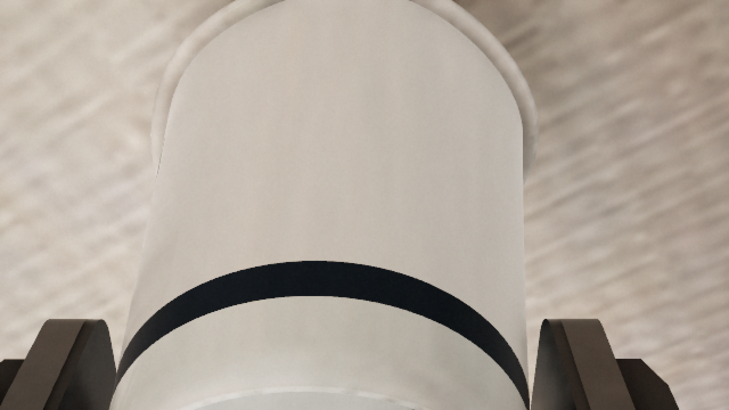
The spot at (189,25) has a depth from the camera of 19.9 cm.
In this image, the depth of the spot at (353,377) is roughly 8.6 cm.
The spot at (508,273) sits 11.6 cm from the camera.
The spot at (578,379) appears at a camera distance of 10.2 cm.
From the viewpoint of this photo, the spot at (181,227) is 11.3 cm away.
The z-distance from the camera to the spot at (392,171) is 11.2 cm.
